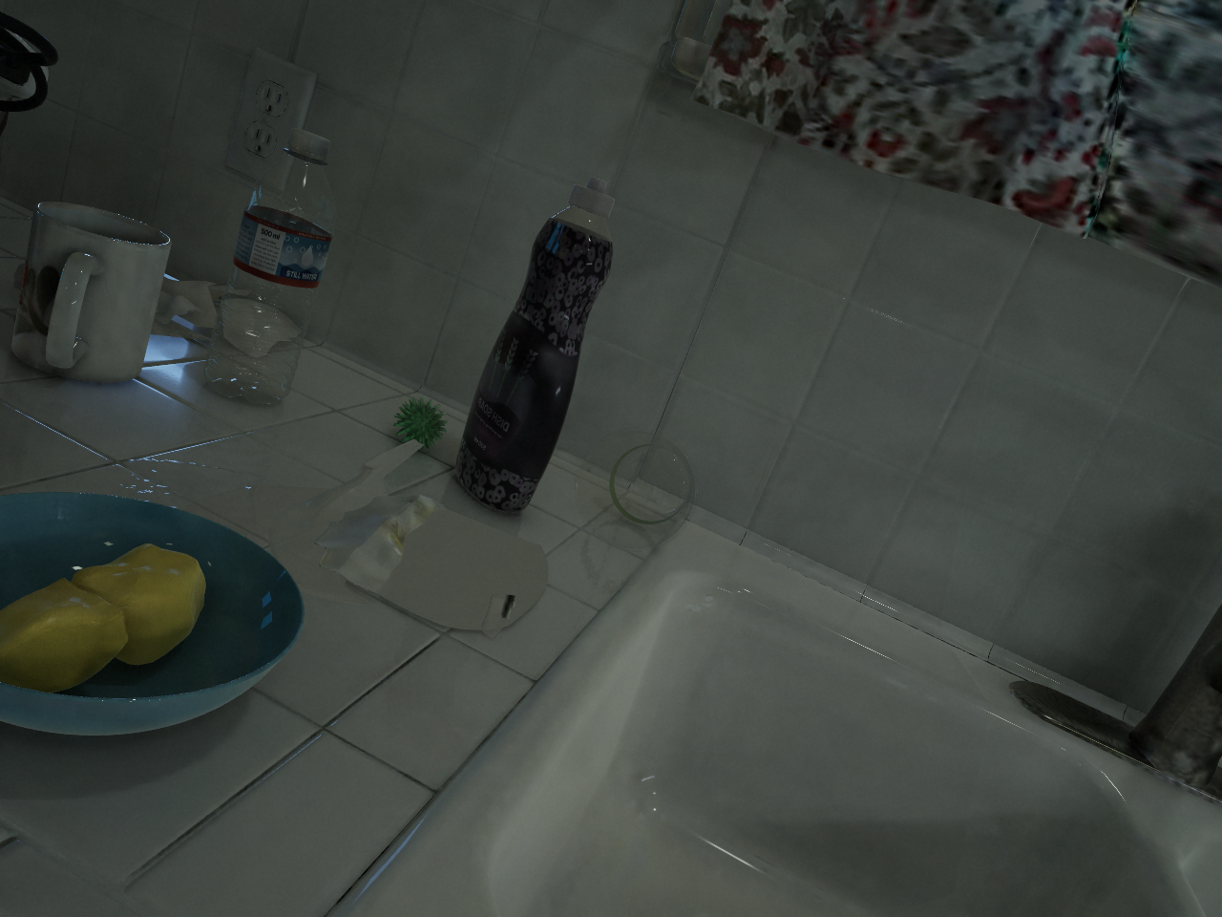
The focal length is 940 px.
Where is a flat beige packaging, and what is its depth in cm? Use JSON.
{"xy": [397, 565], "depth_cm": 54.7}
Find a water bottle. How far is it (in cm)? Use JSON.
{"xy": [283, 302], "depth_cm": 67.6}
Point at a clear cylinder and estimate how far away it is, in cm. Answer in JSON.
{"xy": [613, 484], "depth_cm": 76.8}
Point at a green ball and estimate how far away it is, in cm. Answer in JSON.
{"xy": [428, 423], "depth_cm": 72.7}
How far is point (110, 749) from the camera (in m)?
0.343
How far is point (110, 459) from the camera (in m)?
0.545
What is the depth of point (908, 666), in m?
0.695
